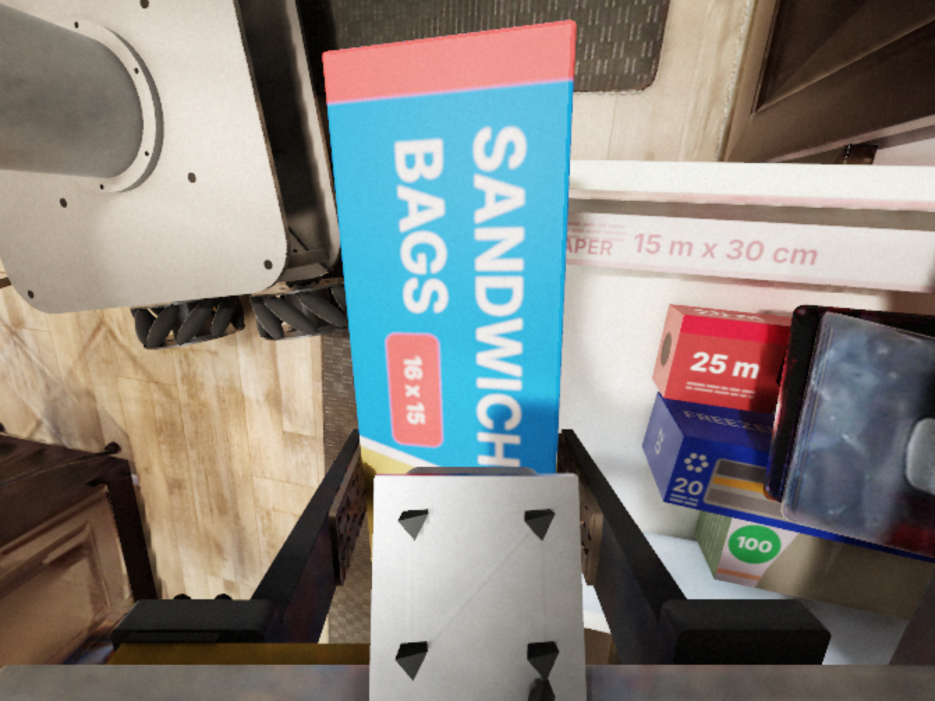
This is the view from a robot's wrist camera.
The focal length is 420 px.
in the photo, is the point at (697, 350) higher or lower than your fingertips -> higher
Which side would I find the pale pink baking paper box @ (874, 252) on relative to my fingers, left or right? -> right
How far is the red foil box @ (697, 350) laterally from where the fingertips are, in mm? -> right 175
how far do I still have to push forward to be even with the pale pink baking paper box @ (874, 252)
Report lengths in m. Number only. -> 0.13
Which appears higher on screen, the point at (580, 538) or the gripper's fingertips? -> the gripper's fingertips
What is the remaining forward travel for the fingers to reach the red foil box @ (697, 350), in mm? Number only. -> 154
